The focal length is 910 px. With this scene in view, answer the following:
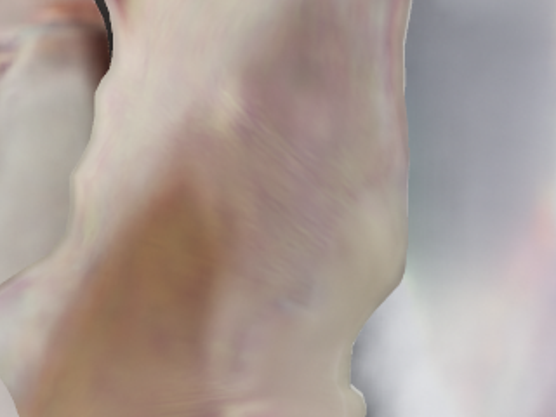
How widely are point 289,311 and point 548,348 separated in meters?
0.06

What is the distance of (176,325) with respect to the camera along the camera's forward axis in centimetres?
13.2

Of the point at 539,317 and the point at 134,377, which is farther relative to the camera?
the point at 539,317

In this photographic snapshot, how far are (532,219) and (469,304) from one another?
1.9 cm

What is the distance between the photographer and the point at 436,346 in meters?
0.16

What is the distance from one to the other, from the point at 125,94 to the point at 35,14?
0.03 metres

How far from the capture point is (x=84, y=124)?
5.24 inches

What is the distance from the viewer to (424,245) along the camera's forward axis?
164 mm

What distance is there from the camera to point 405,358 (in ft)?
0.53

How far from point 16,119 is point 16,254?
20 mm

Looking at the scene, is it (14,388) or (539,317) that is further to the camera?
(539,317)

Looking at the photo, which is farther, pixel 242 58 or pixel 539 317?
pixel 539 317

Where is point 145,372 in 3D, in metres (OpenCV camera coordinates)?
(-0.019, 0.024, 0.132)

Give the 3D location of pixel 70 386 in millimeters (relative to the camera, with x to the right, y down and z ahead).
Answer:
(-30, 26, 132)

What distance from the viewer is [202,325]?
0.13 metres

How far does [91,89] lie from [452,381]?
80mm

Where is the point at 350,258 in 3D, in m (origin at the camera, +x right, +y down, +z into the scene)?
(0.010, 0.007, 0.128)

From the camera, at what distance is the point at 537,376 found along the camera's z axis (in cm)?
16.2

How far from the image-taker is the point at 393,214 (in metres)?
0.12

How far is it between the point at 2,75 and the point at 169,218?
3.2cm

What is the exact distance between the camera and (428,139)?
16.7 cm
